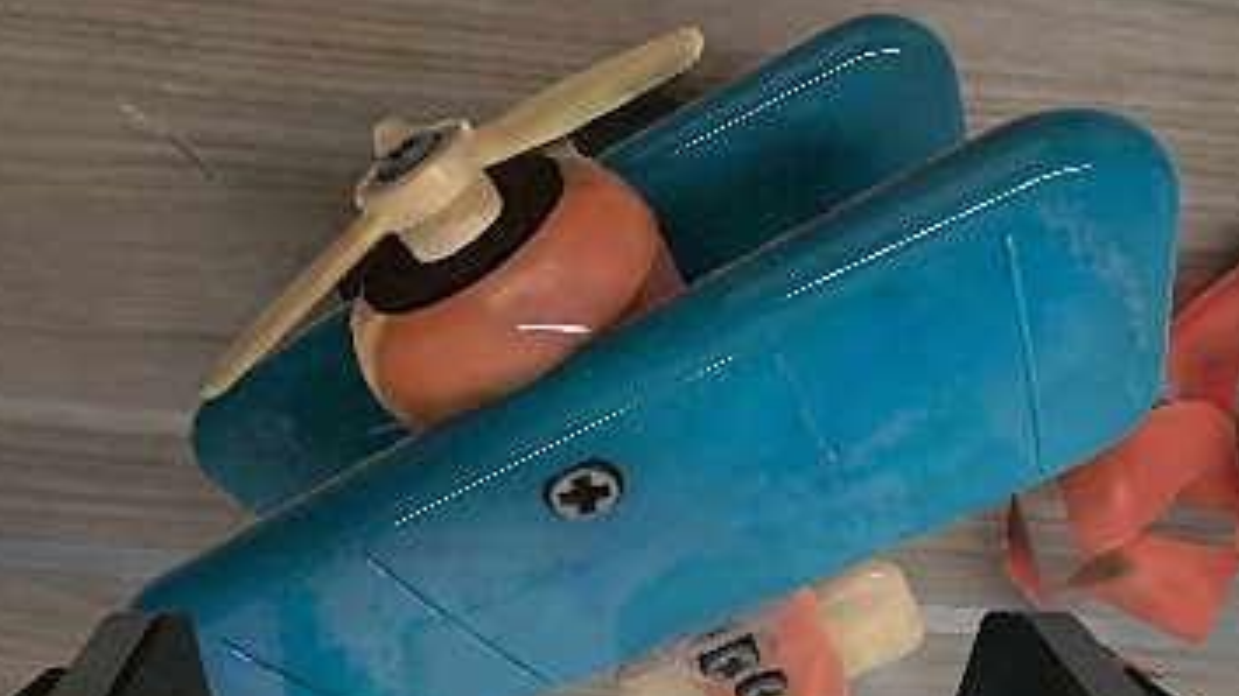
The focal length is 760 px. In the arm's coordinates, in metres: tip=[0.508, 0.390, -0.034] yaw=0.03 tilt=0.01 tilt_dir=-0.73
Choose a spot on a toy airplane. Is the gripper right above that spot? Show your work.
Toy airplane: at (582, 358)
Going straight down, the gripper lands at: (561, 380)
Gap right in the picture ≈ 0.004 m
Gap up in the picture ≈ 0.004 m
Picture right, in the arm's axes = (cos(yaw), sin(yaw)) = (cos(0.03), sin(0.03)) = (1.000, 0.030)
Picture up, in the arm's axes = (-sin(yaw), cos(yaw)) = (-0.030, 1.000)
Move = gap right * picture right + gap up * picture up = 0.004 * (1.000, 0.030) + 0.004 * (-0.030, 1.000) = (0.004, 0.004) m
Target = tip + move = (0.508, 0.390) + (0.004, 0.004) = (0.512, 0.394) m
Distance to move = sqrt(0.004^2 + 0.004^2) = 0.006 m
Lined up (within 0.02 m)? 0.006 < 0.02, so yes
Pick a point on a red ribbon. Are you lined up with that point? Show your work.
Red ribbon: at (1156, 459)
Going straight down, the gripper lands at: (561, 380)
Gap right in the picture ≈ 0.257 m
Gap up in the picture ≈ -0.109 m
Picture right, in the arm's axes = (cos(yaw), sin(yaw)) = (cos(0.03), sin(0.03)) = (1.000, 0.030)
Picture up, in the arm's axes = (-sin(yaw), cos(yaw)) = (-0.030, 1.000)
Move = gap right * picture right + gap up * picture up = 0.257 * (1.000, 0.030) + (-0.109) * (-0.030, 1.000) = (0.260, -0.101) m
Target = tip + move = (0.508, 0.390) + (0.260, -0.101) = (0.768, 0.289) m
Distance to move = sqrt(0.260^2 + (-0.101)^2) = 0.279 m
Lined up (within 0.02 m)? 0.279 >= 0.02, so no
